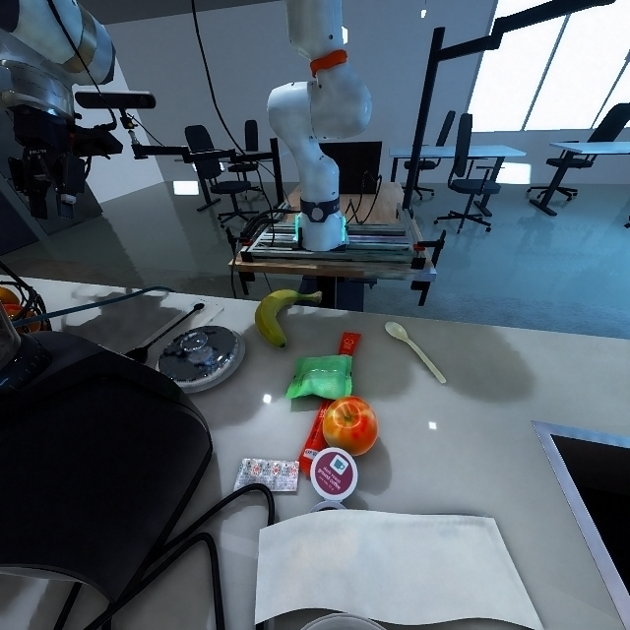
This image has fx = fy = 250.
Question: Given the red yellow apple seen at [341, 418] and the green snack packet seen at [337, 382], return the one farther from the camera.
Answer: It's the green snack packet.

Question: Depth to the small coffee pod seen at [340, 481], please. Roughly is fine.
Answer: Somewhere near 26 cm.

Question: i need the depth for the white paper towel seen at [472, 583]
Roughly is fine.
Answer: Its depth is about 22 cm.

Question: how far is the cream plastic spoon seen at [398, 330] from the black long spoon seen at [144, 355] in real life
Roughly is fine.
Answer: Roughly 48 cm.

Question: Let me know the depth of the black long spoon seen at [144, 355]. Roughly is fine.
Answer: Looks like 45 cm.

